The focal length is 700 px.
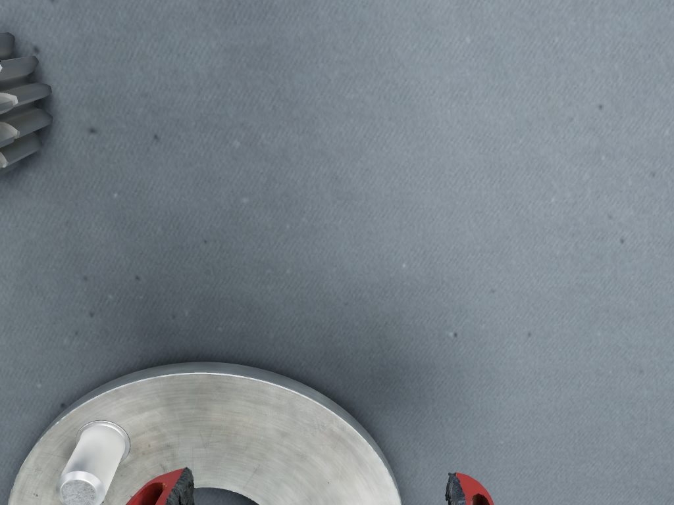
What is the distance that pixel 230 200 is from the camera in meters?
0.210

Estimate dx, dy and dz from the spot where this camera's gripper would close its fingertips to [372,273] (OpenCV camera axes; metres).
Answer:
(0.015, -0.048, 0.048)

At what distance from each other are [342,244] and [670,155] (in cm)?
10.2

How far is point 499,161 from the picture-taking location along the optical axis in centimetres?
21.0

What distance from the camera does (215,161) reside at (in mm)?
206

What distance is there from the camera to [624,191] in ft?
0.703

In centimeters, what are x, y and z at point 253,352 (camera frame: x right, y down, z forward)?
(-2.7, 3.2, 22.7)

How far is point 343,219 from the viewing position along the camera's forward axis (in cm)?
21.4

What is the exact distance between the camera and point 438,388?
23.4 centimetres

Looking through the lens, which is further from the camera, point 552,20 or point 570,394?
point 570,394

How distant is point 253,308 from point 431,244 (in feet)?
0.195

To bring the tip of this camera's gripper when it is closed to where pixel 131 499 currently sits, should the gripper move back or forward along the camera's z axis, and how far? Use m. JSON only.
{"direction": "back", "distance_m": 0.022}

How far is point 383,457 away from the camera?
0.780 ft

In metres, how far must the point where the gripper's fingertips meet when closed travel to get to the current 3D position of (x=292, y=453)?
0.061

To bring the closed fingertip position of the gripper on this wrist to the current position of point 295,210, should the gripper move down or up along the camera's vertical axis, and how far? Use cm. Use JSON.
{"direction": "up", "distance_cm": 6.7}

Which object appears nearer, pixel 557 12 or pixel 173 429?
pixel 557 12

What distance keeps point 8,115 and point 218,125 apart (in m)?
0.055

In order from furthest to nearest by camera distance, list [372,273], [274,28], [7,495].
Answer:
[7,495]
[372,273]
[274,28]

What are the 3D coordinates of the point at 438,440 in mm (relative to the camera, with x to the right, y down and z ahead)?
(35, 65, 241)

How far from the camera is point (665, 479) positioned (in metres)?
0.250

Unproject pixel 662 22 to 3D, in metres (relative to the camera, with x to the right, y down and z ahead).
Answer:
(0.092, -0.065, 0.198)

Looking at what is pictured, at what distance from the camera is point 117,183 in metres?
0.207

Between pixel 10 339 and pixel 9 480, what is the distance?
2.12 inches

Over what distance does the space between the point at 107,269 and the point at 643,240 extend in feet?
0.549

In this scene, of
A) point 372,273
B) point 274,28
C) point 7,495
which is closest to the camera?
point 274,28

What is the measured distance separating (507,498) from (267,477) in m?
0.087
